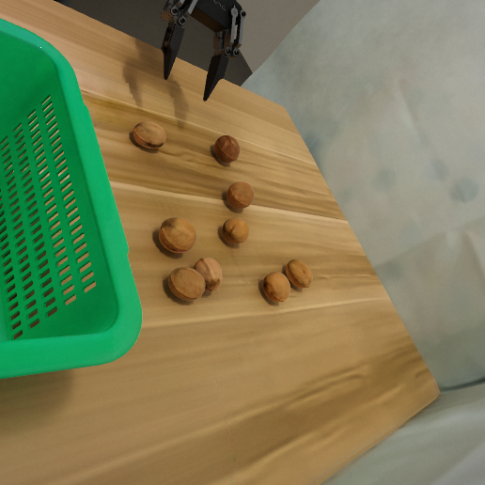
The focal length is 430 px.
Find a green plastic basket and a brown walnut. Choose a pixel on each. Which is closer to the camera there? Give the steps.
Green plastic basket: at (30, 62), depth ≈ 32.1 cm
Brown walnut: at (294, 273), depth ≈ 54.6 cm
Comparison: 32.1 < 54.6
Closer: green plastic basket
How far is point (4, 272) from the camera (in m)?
0.301
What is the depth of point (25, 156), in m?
0.315
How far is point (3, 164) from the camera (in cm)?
33.2
